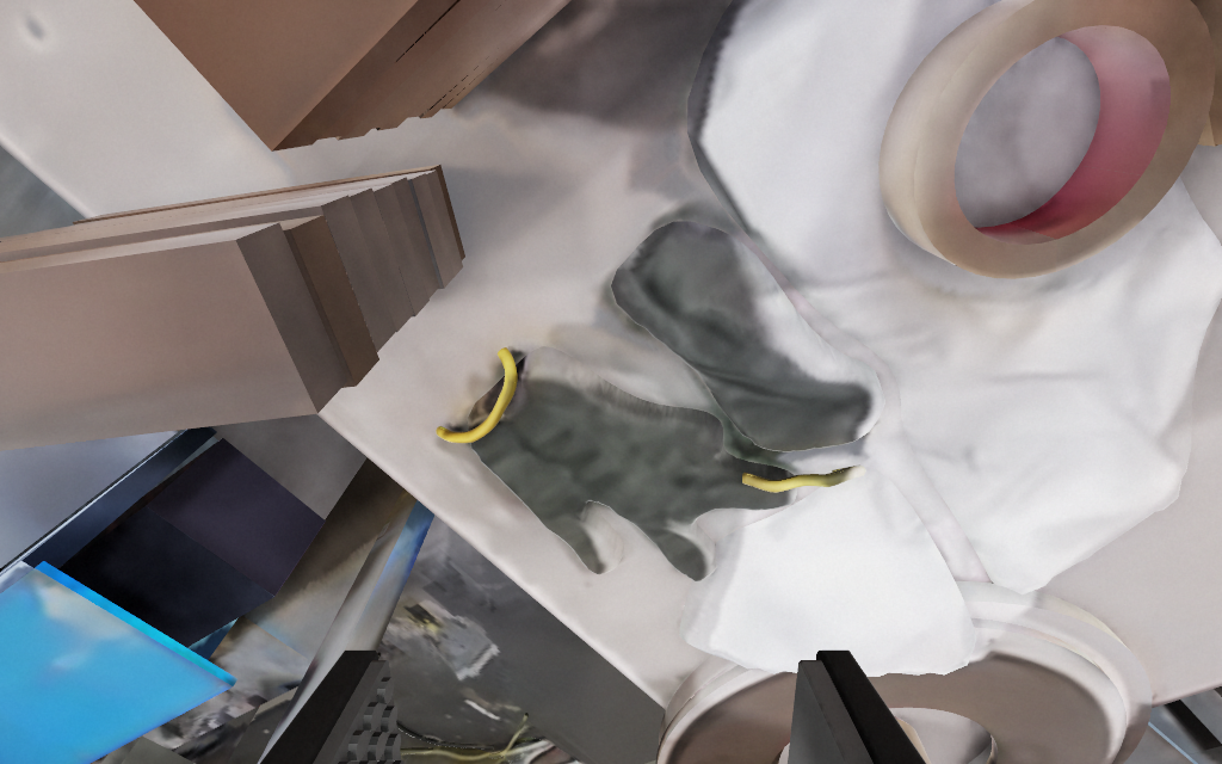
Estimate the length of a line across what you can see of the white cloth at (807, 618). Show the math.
True span ≈ 16.6 cm
Edges: (726, 659), (940, 553)
Span in the image = √((940 - 726)² + (659 - 553)²) = 239 px
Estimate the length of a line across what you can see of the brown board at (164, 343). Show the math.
True span ≈ 4.8 cm
Edges: (153, 241), (175, 430)
Span in the image = √((175 - 153)² + (430 - 241)²) = 190 px
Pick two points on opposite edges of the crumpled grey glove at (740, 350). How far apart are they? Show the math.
True span ≈ 6.2 cm
Edges: (707, 385), (789, 301)
Span in the image = √((789 - 707)² + (385 - 301)²) = 117 px
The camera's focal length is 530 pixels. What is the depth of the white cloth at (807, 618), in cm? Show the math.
Depth = focal length · true span / span in the image = 530 · 16.6 / 239 = 36.8 cm
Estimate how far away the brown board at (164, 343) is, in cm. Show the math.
Depth = focal length · true span / span in the image = 530 · 4.8 / 190 = 13.4 cm
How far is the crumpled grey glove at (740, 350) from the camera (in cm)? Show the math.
Depth = focal length · true span / span in the image = 530 · 6.2 / 117 = 28.1 cm
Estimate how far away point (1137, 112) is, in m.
0.218
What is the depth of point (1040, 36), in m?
0.194
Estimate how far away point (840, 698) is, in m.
0.067
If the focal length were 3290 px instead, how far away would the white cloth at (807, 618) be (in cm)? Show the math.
Depth = focal length · true span / span in the image = 3290 · 16.6 / 239 = 228.5 cm
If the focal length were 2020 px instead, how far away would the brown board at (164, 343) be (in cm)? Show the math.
Depth = focal length · true span / span in the image = 2020 · 4.8 / 190 = 51.0 cm
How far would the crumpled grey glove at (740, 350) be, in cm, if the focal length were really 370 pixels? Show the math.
Depth = focal length · true span / span in the image = 370 · 6.2 / 117 = 19.6 cm
